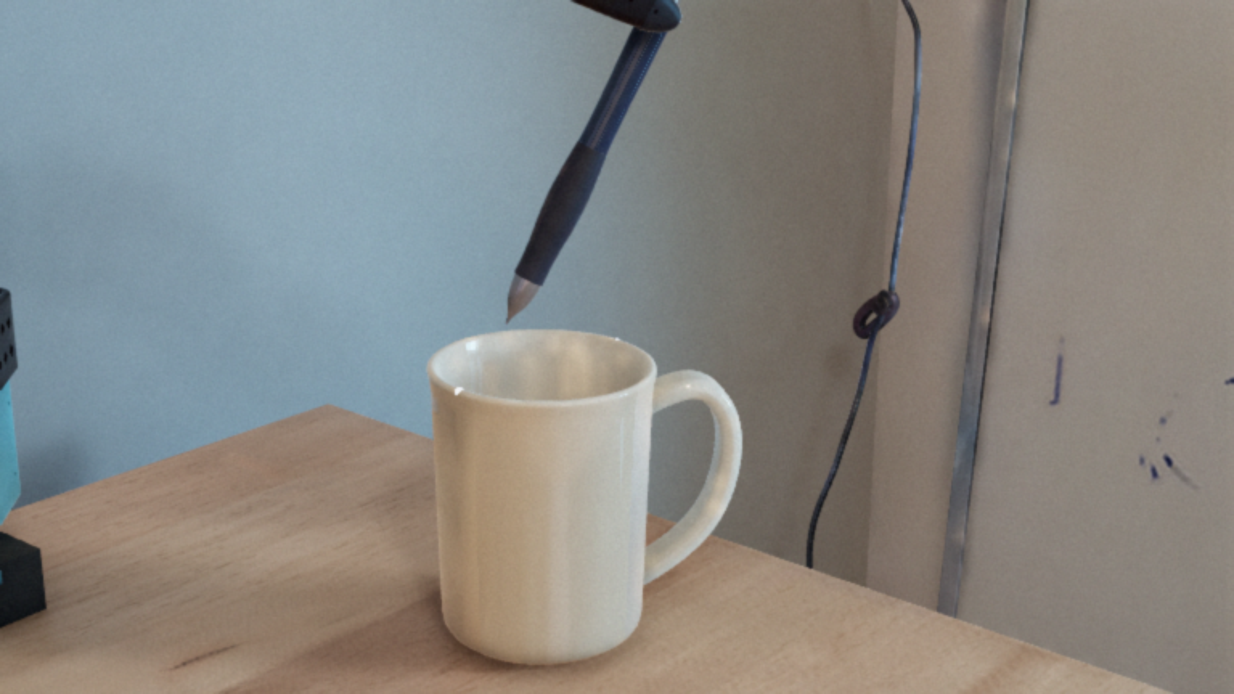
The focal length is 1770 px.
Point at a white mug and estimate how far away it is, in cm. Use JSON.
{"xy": [514, 503], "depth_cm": 58.1}
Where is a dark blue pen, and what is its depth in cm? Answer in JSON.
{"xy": [569, 191], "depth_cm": 57.2}
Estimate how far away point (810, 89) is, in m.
1.328
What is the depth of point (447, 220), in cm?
105.6
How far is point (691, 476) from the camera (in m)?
1.310
